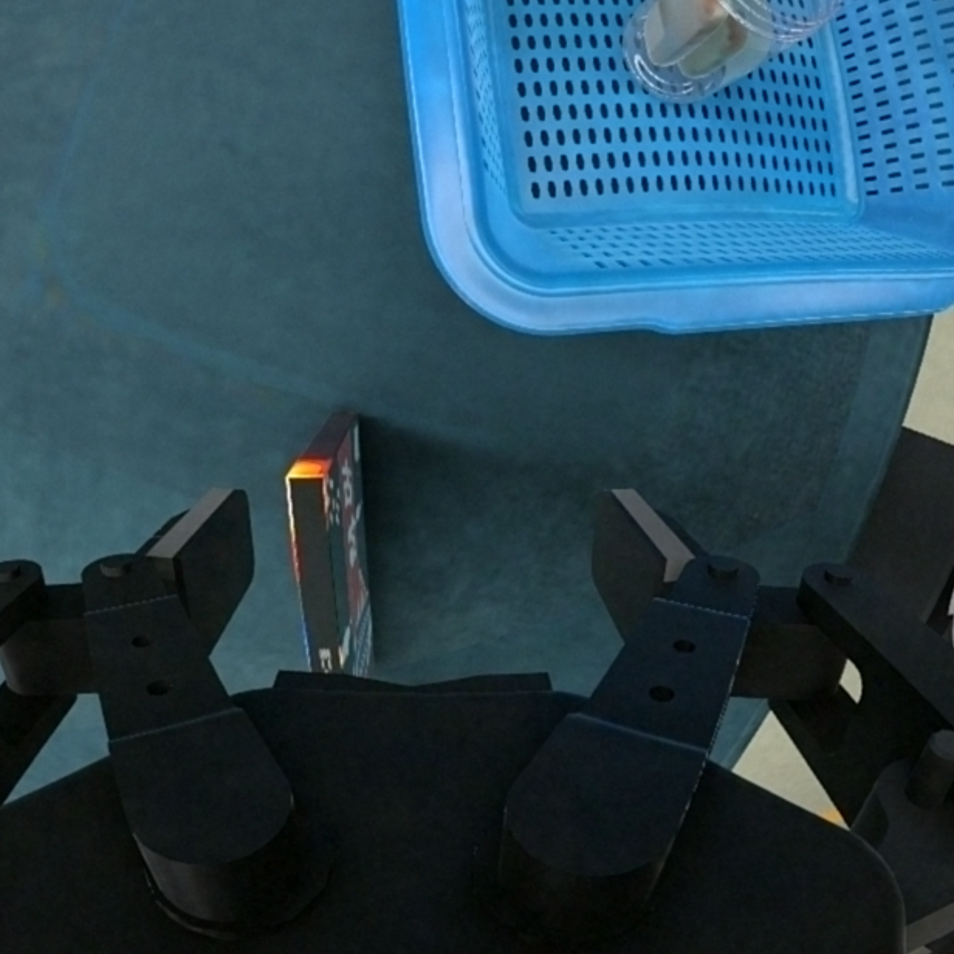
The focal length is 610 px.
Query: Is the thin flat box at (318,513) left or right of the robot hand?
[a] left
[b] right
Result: [a]
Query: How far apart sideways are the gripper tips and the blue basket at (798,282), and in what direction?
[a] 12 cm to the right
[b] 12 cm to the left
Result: [a]
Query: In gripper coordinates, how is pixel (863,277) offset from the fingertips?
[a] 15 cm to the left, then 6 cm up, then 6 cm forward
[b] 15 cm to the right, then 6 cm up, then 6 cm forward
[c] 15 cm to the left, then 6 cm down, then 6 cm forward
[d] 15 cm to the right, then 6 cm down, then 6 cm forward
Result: [b]
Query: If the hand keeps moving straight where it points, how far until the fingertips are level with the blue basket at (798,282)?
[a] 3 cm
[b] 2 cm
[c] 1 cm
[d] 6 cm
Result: [d]
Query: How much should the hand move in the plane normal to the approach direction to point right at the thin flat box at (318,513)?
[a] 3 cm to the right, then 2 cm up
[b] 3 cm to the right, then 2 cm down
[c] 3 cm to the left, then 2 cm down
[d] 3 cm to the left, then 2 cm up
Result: [c]
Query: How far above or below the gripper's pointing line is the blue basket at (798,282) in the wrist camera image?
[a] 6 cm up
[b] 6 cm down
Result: [a]
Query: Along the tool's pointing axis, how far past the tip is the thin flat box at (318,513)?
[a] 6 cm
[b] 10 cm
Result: [a]
